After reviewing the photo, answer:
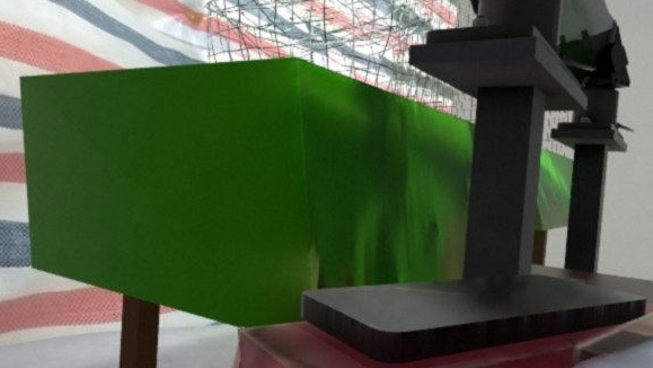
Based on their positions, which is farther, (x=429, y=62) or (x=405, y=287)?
(x=429, y=62)

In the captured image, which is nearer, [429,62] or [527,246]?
[429,62]

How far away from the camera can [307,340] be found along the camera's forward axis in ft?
0.605

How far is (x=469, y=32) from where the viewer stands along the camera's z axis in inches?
13.04

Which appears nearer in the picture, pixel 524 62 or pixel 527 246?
pixel 524 62

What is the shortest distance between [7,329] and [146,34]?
699 millimetres

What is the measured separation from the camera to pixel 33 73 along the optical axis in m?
0.964

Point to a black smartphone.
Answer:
(502,320)

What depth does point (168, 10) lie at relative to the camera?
53.94 inches

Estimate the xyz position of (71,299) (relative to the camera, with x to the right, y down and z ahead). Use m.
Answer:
(-0.439, 0.201, 0.958)

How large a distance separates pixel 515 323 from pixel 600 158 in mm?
669

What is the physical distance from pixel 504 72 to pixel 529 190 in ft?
0.319

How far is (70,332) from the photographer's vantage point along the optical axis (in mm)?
936

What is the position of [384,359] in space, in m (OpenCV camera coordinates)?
(0.018, 0.054, 0.164)

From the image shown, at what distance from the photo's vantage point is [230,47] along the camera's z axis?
1530 millimetres

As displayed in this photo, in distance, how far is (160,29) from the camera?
1.338 meters

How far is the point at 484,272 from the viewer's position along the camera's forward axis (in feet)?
1.312

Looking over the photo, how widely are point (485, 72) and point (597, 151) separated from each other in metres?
0.508
